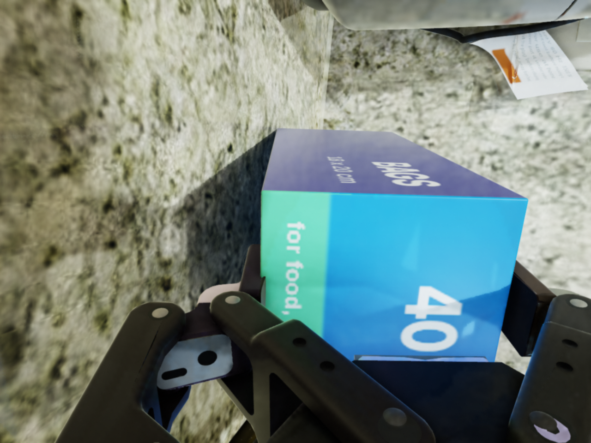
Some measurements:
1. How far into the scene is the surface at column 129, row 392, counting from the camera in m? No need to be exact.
approx. 0.08 m
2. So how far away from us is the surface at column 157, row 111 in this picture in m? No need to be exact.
approx. 0.17 m
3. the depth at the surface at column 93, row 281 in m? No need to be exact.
approx. 0.15 m
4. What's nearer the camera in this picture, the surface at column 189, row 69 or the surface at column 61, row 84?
the surface at column 61, row 84
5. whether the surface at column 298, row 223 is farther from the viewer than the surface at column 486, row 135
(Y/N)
N
